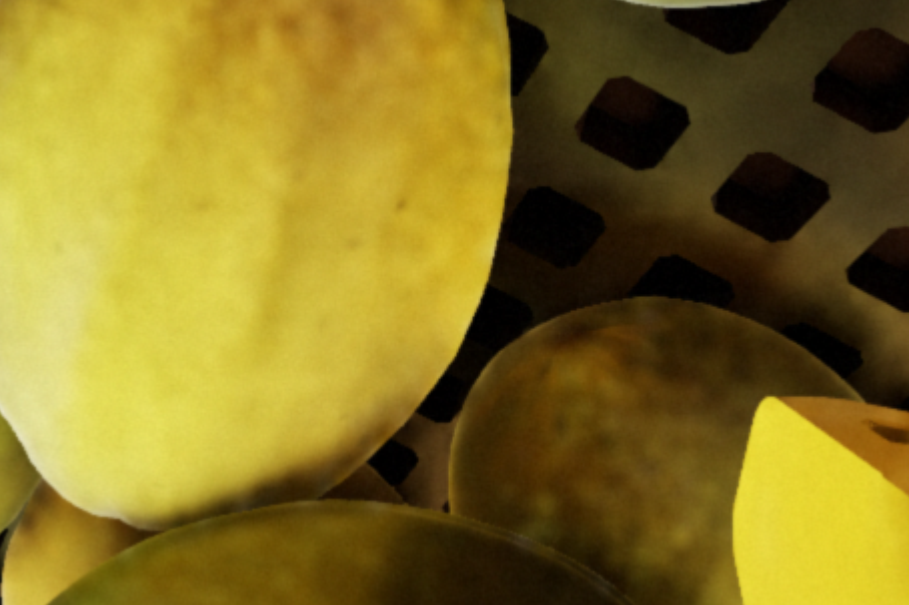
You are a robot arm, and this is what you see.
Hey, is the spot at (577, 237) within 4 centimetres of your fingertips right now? Nope.
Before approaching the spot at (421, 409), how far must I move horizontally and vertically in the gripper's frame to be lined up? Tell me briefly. Move the gripper 2.3 centimetres right and 5.5 centimetres down.
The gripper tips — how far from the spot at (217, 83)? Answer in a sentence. The gap from the gripper tips to the spot at (217, 83) is around 3.3 centimetres.
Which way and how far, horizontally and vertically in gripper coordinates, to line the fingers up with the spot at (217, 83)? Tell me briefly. Move 0.3 centimetres left and 2.3 centimetres up.
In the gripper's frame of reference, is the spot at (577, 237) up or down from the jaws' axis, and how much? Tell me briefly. The gripper should go 2.1 centimetres down.
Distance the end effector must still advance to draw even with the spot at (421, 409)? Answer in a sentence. Along the gripper's pointing direction, the spot at (421, 409) lies ahead of the fingertips by 8.5 centimetres.
